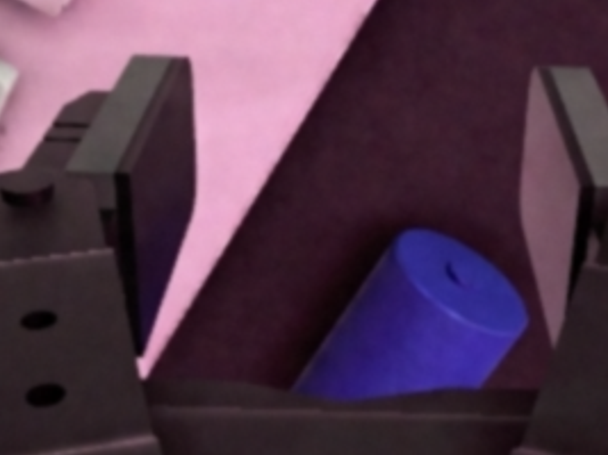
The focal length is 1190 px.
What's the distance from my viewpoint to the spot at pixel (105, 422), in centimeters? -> 7.5 centimeters.
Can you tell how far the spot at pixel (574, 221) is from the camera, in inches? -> 4.7 inches.
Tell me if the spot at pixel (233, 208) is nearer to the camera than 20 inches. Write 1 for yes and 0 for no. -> 1
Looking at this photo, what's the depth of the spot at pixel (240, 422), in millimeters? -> 84 millimeters.
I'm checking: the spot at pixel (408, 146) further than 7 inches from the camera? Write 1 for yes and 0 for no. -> 1
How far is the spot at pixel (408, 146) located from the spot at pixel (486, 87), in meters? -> 0.020 meters.
